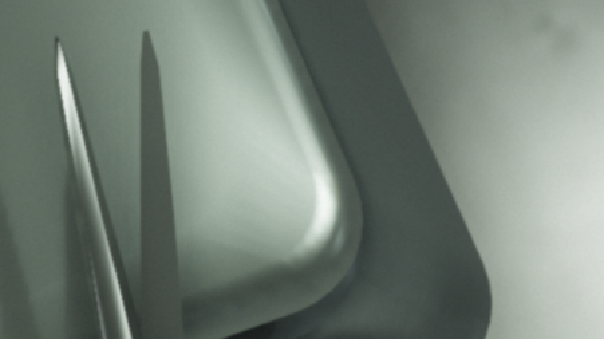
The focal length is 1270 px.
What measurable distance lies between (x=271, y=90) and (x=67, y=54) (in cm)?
2.7

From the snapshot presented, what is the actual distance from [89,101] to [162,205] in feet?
0.107

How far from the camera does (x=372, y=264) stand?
0.197 m

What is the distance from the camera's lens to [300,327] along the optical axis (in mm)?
190

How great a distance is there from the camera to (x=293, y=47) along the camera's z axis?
0.568ft

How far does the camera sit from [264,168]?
0.164 m

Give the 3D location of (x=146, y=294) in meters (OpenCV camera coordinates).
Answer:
(-0.017, 0.013, 0.136)

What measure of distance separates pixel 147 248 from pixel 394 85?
137mm

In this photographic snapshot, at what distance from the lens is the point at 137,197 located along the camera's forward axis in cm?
16.2

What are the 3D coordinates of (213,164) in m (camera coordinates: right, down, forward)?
(-0.011, -0.001, 0.164)

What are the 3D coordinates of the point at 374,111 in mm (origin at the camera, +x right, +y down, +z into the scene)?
(13, -10, 234)

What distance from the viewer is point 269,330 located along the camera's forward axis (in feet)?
0.618

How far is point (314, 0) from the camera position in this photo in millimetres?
231

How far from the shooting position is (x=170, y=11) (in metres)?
0.170

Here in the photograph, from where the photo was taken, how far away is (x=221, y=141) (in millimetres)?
165
